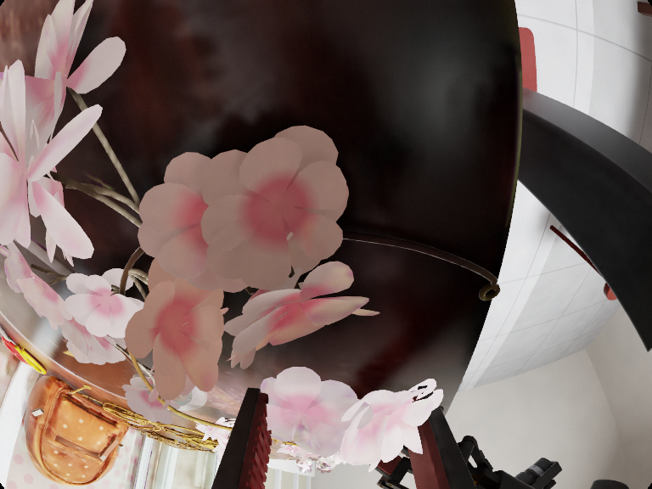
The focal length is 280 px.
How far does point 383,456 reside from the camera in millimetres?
72

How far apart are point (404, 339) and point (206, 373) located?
3.91 inches

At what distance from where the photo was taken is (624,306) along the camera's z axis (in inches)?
8.13

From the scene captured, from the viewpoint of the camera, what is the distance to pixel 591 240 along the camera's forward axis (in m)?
0.273

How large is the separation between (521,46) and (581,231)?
633 millimetres

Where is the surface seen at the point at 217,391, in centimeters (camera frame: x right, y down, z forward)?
(-9.0, 12.2, 19.7)

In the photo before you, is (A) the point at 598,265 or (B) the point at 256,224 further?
(A) the point at 598,265

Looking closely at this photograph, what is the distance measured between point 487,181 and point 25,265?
0.190 meters

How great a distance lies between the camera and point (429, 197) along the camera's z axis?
0.270ft

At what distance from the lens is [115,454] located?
33.2 centimetres

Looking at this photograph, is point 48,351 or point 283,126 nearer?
point 283,126

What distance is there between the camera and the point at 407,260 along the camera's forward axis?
9.9 cm

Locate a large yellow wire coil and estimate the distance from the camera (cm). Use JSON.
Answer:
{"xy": [191, 437], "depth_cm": 33.6}

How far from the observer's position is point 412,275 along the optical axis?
10.5 centimetres

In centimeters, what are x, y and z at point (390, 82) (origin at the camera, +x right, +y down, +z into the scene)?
(1.6, -4.1, 6.1)

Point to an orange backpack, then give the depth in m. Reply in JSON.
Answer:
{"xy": [79, 432], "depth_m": 0.264}

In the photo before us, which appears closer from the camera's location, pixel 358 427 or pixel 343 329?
pixel 358 427

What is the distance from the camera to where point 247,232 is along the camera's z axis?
0.219 ft

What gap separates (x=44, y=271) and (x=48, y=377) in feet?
1.579
